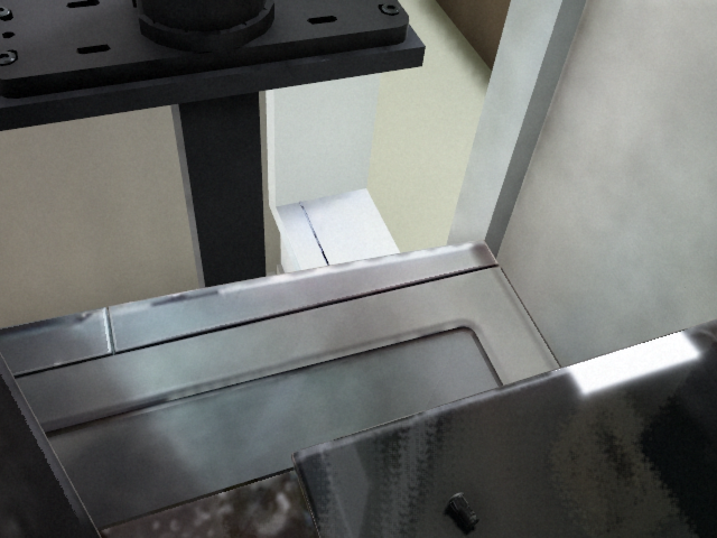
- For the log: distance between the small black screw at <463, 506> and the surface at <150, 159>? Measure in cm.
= 93.5
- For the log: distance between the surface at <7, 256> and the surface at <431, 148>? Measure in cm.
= 99.3
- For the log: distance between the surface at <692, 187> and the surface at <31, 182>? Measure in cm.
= 93.0
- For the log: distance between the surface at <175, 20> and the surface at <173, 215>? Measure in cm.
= 85.7
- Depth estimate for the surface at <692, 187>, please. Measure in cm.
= 31.3
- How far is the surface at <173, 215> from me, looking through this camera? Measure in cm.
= 115.0
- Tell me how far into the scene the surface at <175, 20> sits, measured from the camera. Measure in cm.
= 32.2
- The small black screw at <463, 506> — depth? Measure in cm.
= 21.1
